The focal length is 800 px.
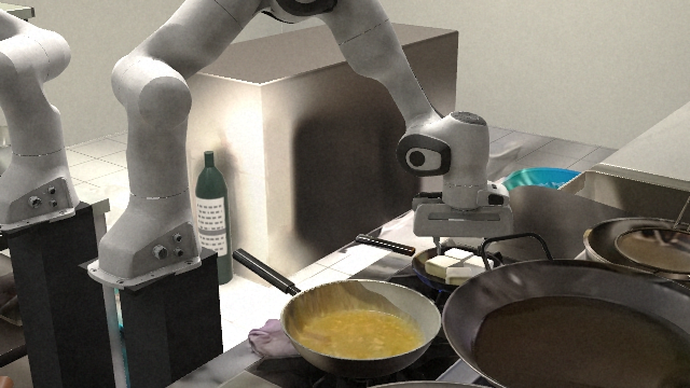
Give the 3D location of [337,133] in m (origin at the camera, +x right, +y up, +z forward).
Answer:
(-0.031, 0.269, 3.510)

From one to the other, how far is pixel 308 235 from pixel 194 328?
6.331 ft

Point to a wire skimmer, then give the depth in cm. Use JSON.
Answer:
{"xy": [676, 258], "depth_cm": 140.8}

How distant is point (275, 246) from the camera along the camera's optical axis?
10.955ft

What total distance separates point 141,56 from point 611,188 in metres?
1.460

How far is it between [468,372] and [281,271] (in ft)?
7.313

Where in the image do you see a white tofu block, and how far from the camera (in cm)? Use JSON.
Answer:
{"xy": [441, 265], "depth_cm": 169.1}

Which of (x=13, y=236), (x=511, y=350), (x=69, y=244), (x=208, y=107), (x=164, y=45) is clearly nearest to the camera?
(x=511, y=350)

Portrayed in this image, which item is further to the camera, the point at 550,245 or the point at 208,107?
the point at 208,107

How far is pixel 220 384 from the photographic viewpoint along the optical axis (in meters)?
1.377

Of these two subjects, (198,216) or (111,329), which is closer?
(111,329)

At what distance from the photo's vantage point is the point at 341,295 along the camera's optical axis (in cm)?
153.6

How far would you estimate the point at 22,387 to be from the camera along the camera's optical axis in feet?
7.838

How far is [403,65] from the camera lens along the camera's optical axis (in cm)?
156.5

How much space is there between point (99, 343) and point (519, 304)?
1101mm

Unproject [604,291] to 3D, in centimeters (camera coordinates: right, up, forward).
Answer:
(42.6, -16.0, 130.5)

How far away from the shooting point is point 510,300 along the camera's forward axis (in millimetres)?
1298

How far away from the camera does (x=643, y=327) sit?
1216mm

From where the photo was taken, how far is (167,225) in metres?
1.484
